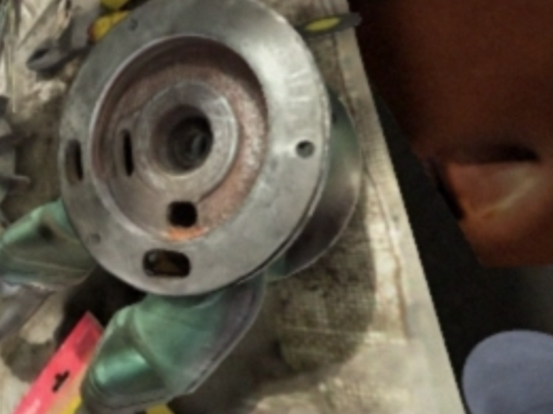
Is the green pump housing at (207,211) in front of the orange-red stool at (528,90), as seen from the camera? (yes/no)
yes
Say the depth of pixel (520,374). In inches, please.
About 28.3 inches.
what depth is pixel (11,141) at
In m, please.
Somewhere near 0.255 meters.
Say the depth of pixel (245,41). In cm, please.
Roughly 13.9 centimeters.
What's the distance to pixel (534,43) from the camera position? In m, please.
0.458 meters.
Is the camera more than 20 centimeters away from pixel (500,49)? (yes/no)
yes
